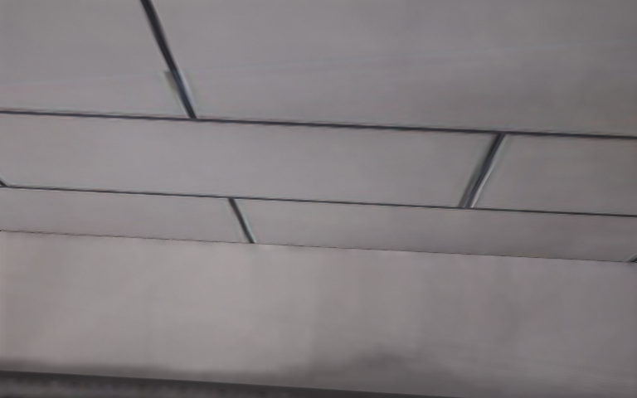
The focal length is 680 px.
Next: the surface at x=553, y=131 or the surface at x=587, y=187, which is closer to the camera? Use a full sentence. Comparing how far the surface at x=553, y=131 and the surface at x=587, y=187 are from the camera, the nearer is the surface at x=553, y=131.
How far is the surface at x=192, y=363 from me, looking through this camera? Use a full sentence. From the viewpoint of this photo, the surface at x=192, y=363 is 170mm away.
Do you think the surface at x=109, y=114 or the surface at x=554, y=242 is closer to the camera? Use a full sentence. Out of the surface at x=109, y=114 and the surface at x=554, y=242, closest to the camera is the surface at x=109, y=114.
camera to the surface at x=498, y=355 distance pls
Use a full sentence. As far as I can tell, the surface at x=498, y=355 is 168mm from the camera.
